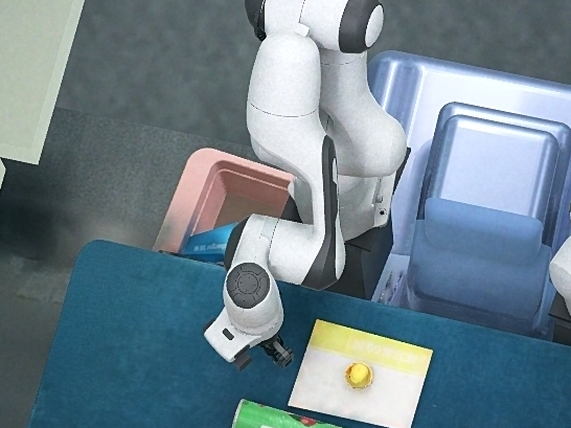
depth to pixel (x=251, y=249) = 4.06 meters
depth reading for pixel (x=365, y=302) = 4.53 meters
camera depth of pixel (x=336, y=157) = 4.05 meters
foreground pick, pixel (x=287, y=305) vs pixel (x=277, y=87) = pixel (x=277, y=87)
